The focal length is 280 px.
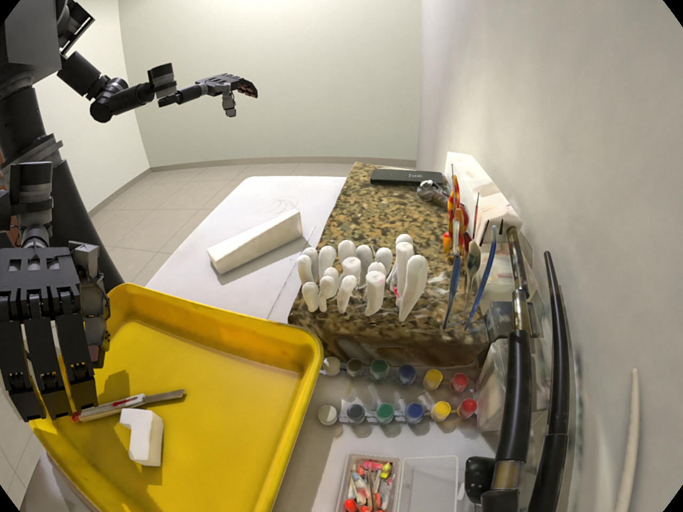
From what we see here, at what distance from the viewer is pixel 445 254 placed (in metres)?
0.39

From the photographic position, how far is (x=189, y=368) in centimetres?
30.5

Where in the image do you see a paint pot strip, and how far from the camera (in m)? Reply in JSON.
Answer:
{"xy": [411, 413], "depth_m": 0.246}

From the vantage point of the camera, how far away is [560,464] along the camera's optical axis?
0.428ft

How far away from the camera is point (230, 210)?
0.62m

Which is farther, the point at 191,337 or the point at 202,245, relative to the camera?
the point at 202,245

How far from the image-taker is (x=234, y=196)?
68.0cm

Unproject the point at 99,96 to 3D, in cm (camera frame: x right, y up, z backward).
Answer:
(-81.8, 54.1, -59.8)

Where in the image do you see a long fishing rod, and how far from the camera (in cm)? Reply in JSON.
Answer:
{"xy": [556, 421], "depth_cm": 16.0}

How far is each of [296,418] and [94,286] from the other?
294 millimetres

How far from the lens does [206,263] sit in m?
0.47

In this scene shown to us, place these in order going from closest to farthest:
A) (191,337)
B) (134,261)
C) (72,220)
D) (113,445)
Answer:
(113,445)
(191,337)
(72,220)
(134,261)

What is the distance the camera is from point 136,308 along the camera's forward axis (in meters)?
0.37

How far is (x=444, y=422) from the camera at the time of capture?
0.25m

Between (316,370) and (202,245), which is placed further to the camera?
(202,245)

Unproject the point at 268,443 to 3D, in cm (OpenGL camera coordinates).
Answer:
(-7.4, -19.0, -23.8)

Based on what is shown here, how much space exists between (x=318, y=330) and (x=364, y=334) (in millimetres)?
51

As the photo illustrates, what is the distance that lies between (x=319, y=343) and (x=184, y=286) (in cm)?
28.2

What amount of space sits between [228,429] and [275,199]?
0.52 meters

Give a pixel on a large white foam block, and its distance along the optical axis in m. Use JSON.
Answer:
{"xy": [277, 228], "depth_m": 0.477}

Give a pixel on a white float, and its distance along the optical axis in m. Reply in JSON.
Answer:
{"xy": [418, 265], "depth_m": 0.237}
